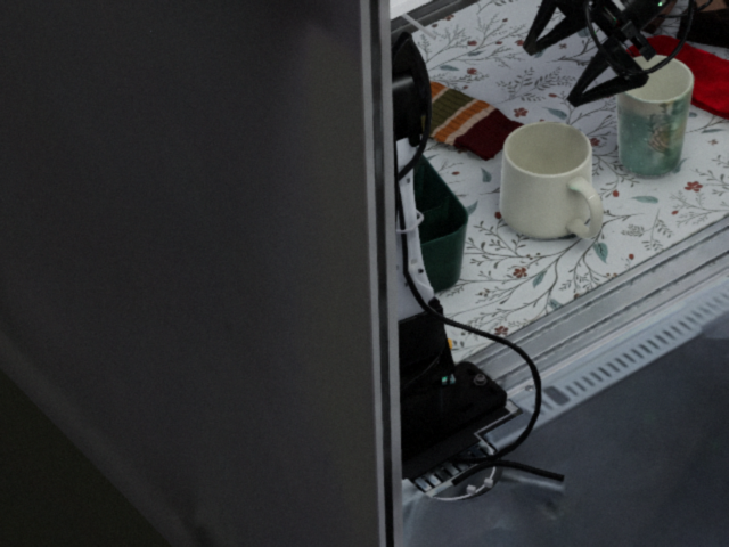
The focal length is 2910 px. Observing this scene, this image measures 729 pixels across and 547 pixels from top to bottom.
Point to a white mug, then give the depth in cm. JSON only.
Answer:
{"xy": [550, 176], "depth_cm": 306.4}

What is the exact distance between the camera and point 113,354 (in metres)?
2.856

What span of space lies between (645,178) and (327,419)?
0.813 meters

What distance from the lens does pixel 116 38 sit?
252.3 cm

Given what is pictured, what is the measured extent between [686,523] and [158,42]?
737mm

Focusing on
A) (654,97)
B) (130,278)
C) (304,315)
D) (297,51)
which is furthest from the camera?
(654,97)

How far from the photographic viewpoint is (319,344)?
2.442 metres

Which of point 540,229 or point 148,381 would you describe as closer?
point 148,381

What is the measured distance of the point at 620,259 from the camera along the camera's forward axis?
309.6 cm

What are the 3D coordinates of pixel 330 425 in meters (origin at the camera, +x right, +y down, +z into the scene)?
(-0.029, 0.130, 2.493)

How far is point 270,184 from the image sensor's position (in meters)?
2.388

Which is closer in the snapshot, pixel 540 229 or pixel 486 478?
pixel 486 478

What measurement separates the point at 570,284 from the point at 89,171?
0.606m

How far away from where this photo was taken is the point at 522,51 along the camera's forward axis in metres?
3.372

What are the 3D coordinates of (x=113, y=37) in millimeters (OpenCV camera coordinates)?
(-218, -205, 2528)

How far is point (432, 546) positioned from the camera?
9.140ft

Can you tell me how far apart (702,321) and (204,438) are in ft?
1.883

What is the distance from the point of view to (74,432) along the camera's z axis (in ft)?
9.990
